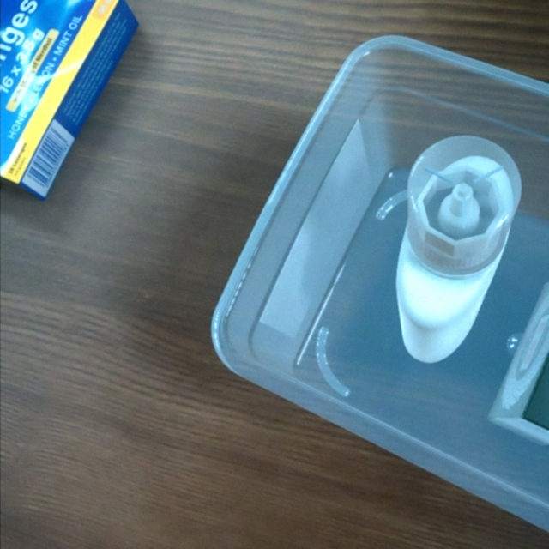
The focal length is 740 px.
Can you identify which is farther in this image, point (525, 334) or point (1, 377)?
point (1, 377)

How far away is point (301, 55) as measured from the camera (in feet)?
1.222

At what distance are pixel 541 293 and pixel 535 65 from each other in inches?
4.41

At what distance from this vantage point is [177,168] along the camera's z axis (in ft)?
1.213

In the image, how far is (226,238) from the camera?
0.355m

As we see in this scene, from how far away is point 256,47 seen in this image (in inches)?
14.90

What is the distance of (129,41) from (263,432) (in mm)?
217

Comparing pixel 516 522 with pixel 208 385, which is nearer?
pixel 516 522

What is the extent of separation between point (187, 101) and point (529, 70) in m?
0.168

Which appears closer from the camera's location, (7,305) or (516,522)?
(516,522)

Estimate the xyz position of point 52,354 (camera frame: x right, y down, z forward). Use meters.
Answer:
(-0.107, 0.039, 0.357)

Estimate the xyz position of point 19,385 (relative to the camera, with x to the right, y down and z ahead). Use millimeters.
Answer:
(-123, 54, 356)

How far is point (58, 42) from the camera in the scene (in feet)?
1.212

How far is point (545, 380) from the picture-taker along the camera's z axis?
0.831 ft

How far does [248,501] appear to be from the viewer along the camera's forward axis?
0.323 m

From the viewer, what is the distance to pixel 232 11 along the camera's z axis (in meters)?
0.386
